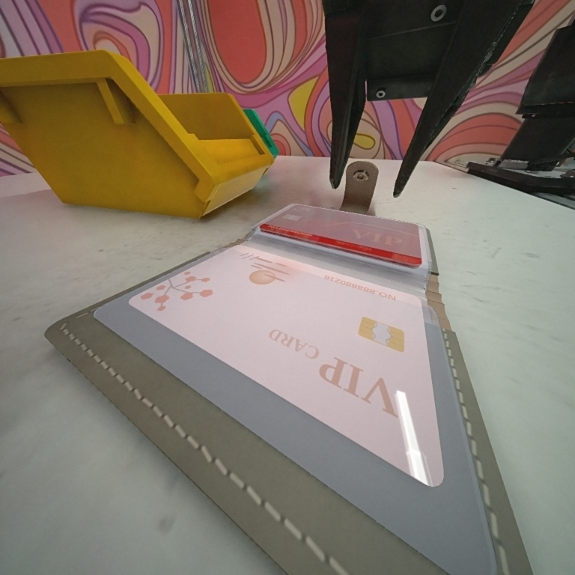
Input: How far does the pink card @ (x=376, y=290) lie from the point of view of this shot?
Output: Close to 0.067 m.
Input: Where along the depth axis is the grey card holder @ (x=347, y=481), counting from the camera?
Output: 0.027 m from the camera.
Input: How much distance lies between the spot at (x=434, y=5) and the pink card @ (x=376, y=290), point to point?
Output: Just about 0.147 m.
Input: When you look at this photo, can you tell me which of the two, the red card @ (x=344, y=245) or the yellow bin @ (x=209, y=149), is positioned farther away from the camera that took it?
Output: The yellow bin, by depth.
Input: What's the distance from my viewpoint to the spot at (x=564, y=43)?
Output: Around 0.205 m.
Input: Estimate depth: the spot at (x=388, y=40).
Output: Somewhere near 0.107 m.
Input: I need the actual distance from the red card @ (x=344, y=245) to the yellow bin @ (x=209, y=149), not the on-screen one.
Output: Looks like 0.113 m.
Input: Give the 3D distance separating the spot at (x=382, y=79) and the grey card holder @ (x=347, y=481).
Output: Approximately 0.217 m.
